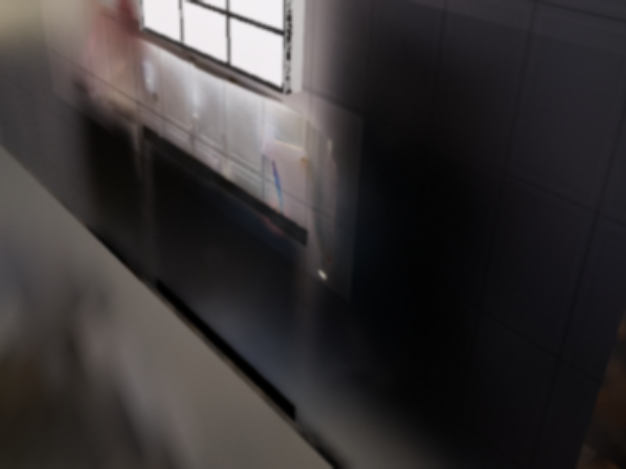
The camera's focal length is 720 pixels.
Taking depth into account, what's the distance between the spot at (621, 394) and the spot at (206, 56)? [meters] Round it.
2.0 meters
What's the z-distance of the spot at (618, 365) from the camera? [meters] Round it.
2.8 meters
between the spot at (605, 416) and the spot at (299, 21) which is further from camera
the spot at (605, 416)
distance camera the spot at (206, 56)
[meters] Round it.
2.6 meters
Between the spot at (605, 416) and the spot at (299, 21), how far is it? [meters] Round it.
1.9 meters
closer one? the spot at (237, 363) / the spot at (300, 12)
the spot at (300, 12)
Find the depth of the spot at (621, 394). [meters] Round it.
2.8 meters
